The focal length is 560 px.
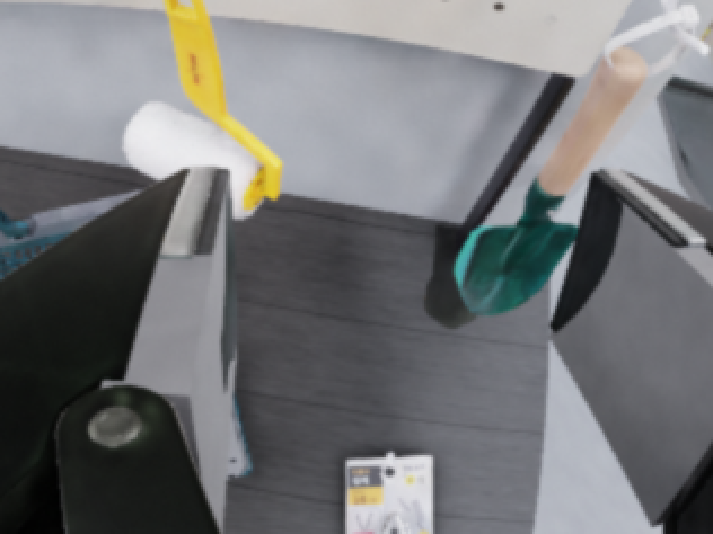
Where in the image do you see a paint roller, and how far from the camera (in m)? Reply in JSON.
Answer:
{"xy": [147, 145], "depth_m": 0.275}

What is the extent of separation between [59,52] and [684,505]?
459mm

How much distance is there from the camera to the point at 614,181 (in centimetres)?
6.9

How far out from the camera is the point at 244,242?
51.8cm

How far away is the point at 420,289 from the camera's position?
0.522 m

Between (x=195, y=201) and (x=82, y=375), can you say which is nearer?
(x=82, y=375)

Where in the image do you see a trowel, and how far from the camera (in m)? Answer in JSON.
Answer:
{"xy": [490, 255], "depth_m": 0.305}

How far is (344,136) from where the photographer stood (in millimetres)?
441

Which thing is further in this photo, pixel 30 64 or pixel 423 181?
pixel 423 181

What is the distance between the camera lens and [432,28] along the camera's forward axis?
0.281 metres

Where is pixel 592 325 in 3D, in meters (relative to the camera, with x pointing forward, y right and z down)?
(0.072, 0.032, 0.008)

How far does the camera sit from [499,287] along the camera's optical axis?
1.095 feet

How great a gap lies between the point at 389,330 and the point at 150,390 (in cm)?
47.5

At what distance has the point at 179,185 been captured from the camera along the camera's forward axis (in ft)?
0.194

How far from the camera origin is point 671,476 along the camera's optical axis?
53mm

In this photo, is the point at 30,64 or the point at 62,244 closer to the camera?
the point at 62,244

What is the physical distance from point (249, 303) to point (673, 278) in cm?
46.1

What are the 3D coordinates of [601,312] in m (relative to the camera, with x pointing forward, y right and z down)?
(0.070, 0.033, 0.006)

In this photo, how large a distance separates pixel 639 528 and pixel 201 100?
1541 mm
